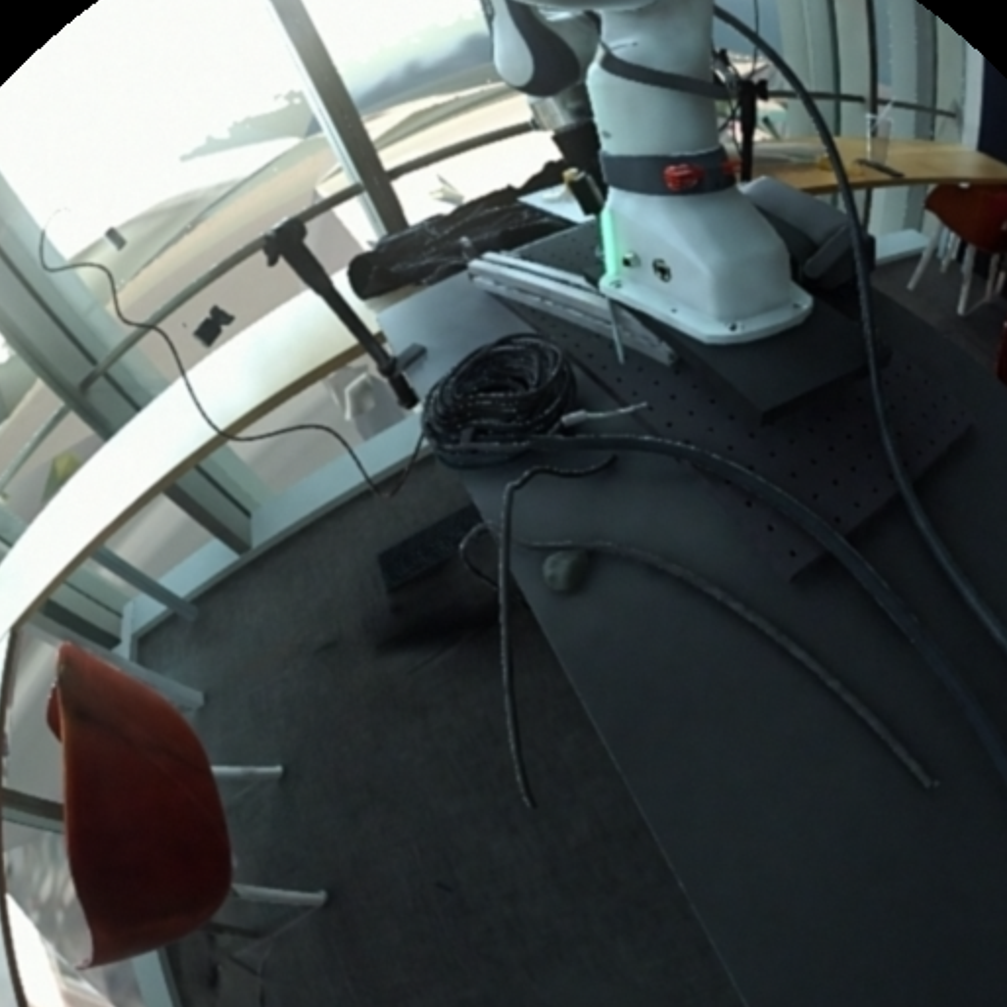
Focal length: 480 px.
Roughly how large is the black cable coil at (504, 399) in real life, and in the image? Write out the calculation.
Real size ≈ 15.5 cm
Endpoints: (427, 438), (571, 366)
Size in pixels = sqrt((571 - 427)^2 + (438 - 366)^2) = 161 px
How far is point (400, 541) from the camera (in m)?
1.464
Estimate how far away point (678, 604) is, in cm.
31.7
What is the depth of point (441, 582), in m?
1.350
